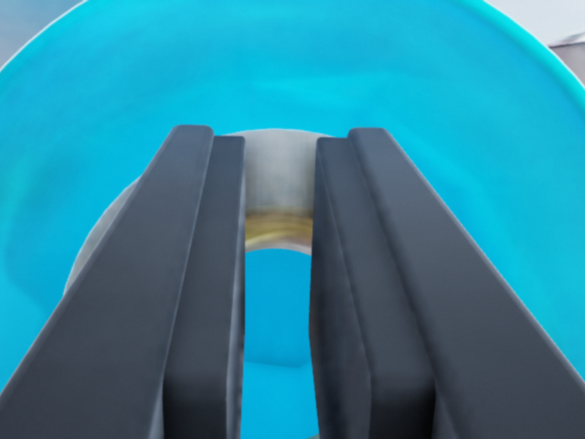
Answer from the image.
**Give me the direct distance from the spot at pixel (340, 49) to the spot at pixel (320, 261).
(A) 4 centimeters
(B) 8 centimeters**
A

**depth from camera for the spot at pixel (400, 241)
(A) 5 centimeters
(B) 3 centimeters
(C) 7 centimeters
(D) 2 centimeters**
A

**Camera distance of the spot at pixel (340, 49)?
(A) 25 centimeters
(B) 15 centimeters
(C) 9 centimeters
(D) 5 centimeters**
C

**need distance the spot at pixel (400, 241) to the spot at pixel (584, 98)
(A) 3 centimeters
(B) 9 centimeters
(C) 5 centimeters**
A

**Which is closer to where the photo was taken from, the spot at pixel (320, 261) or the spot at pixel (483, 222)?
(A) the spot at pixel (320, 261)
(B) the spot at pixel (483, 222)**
A

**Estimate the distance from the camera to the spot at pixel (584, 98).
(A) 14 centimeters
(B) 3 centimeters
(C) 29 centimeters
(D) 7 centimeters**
D

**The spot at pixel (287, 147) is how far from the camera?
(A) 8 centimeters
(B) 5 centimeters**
A

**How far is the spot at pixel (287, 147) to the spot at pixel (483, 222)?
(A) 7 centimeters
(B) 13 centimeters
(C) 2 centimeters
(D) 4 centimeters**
D

